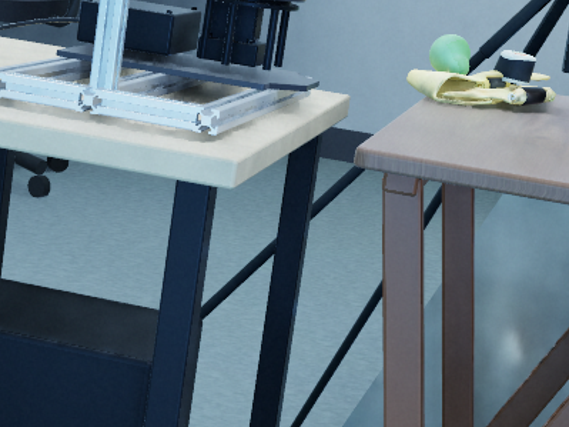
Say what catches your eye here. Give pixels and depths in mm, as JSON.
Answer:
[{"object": "sushi roll", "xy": [514, 62], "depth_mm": 1781}, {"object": "yellow cloth", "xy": [435, 89], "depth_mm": 1693}, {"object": "green pear", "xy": [455, 47], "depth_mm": 1763}]

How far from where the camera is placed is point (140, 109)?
142.8cm

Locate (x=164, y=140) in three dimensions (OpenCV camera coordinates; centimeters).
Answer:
(-9.4, -5.7, 138.6)

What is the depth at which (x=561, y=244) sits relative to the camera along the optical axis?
6.763 feet

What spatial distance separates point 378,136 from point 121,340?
0.930ft

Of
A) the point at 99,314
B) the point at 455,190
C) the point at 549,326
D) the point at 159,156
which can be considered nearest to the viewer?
the point at 159,156

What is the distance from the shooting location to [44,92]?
1.443m

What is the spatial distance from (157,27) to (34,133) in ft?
0.952

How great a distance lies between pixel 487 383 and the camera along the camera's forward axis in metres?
2.054

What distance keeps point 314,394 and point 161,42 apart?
981mm

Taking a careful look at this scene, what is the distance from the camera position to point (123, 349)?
147.7cm

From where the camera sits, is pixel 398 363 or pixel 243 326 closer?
pixel 398 363

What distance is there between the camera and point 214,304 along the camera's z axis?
2.032m

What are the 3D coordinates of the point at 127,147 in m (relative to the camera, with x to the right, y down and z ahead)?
(-0.121, -0.051, 1.363)

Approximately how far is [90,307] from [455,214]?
41.3 centimetres

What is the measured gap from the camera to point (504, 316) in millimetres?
2060

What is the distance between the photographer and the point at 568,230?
206.2cm

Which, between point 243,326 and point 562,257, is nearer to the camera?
point 562,257
